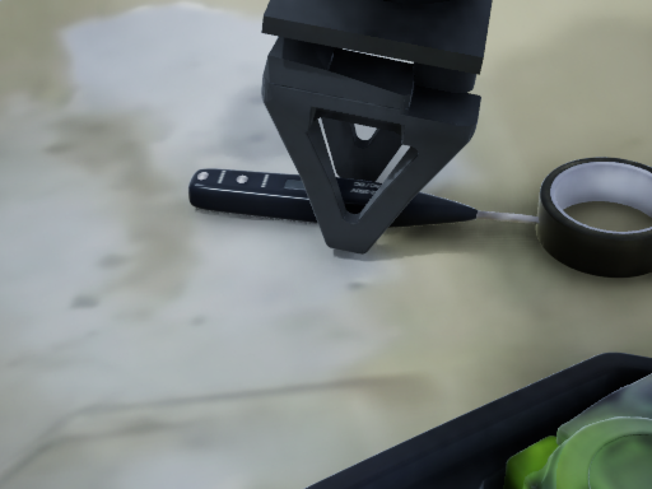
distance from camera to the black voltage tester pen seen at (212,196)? ~20.2 inches.
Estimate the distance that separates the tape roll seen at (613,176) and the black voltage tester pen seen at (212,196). ~5.8 inches.
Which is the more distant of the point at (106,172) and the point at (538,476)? The point at (106,172).
